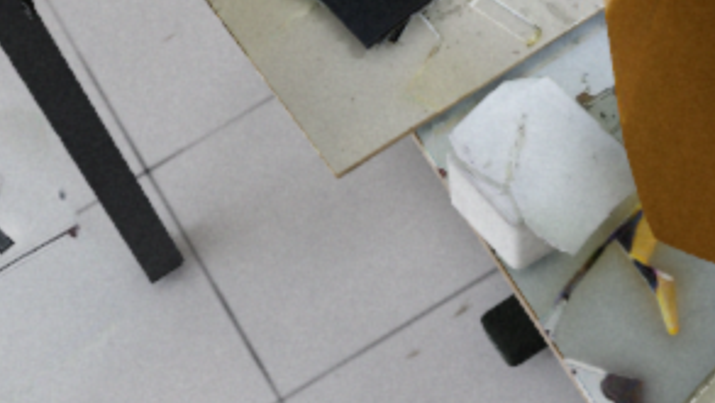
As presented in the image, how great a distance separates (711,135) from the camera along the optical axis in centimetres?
189.3

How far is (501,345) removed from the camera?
2.81 m

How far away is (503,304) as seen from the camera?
2.82 m

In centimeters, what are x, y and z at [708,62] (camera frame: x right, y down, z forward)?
(23.6, -9.4, 189.7)

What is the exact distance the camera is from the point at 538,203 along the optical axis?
79.43 inches

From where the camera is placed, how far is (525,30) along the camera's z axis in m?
2.16

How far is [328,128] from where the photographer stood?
7.069ft

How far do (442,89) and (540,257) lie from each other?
6.11 inches

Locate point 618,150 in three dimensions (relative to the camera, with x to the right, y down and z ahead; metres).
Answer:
(0.188, -0.037, 2.028)

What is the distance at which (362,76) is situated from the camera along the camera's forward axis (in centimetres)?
216.8

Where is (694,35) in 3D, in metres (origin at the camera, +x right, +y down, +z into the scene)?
(0.227, -0.112, 1.900)

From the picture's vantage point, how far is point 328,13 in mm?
2195

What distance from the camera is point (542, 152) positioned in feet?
6.67
